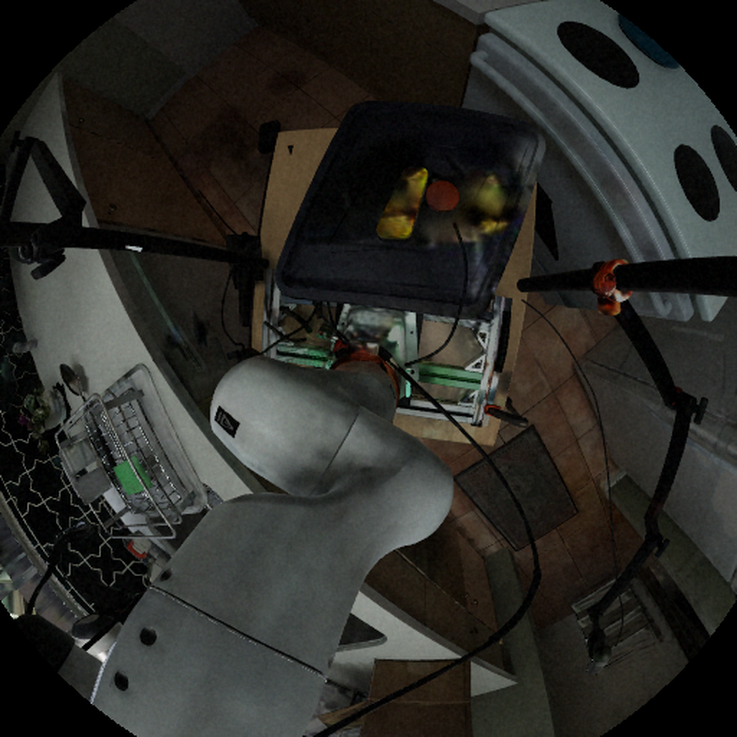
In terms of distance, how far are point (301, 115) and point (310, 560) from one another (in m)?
1.748

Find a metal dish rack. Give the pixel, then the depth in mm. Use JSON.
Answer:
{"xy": [130, 398], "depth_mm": 468}

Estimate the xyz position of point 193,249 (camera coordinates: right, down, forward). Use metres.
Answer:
(-0.260, -0.177, 0.369)

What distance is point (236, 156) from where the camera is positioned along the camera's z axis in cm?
121.7

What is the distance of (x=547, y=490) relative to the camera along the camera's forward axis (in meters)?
1.384

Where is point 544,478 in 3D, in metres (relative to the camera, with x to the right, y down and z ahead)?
(0.967, 0.604, 1.371)

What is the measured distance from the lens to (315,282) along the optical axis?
428 millimetres

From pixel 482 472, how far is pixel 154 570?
1481mm

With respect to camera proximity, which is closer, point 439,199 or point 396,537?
point 396,537

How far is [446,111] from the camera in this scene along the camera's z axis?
12.97 inches

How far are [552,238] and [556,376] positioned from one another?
0.760m

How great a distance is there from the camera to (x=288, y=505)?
150 mm

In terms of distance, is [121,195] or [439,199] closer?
[439,199]

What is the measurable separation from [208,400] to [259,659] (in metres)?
0.658

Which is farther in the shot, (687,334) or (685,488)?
(687,334)

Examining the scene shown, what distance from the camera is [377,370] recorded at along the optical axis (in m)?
0.408

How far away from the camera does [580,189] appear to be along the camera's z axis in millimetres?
471

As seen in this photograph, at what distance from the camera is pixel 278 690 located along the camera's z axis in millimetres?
66
